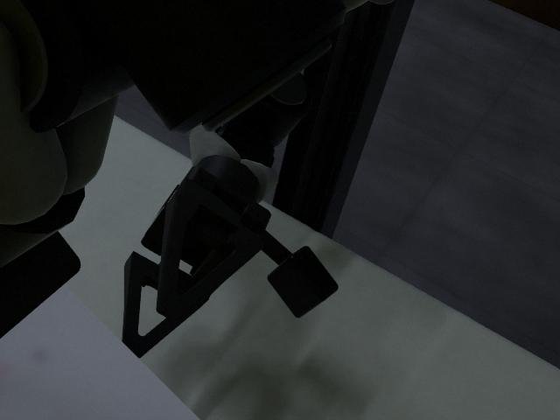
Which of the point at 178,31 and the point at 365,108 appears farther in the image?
the point at 365,108

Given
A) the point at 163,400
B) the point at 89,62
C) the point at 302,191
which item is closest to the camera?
the point at 89,62

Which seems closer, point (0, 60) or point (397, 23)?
point (0, 60)

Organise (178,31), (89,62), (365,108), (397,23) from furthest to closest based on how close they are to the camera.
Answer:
1. (365,108)
2. (397,23)
3. (89,62)
4. (178,31)

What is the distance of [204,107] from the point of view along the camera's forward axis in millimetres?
170

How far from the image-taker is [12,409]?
36.2cm

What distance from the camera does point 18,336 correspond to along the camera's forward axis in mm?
383

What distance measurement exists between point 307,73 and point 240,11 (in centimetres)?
79.2

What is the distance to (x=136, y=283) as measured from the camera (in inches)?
18.60

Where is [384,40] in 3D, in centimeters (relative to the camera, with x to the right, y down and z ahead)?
(14.1, -22.8, 87.3)

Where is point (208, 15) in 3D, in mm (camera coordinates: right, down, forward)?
(-18, -48, 161)

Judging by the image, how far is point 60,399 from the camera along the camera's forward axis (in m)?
0.377

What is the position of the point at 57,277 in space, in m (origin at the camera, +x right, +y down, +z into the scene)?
(-0.101, 0.031, 0.295)

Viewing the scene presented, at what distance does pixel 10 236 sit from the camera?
0.782ft

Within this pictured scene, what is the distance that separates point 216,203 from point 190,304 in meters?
0.069

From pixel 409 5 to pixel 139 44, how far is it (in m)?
0.793

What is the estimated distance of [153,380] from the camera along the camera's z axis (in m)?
0.409

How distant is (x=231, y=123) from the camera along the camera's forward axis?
1.793ft

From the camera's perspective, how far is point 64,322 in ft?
1.311

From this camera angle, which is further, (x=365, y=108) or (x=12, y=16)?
(x=365, y=108)

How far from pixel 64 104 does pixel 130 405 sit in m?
0.250

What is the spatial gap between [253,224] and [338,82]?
1.728ft

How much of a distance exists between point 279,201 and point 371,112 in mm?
222
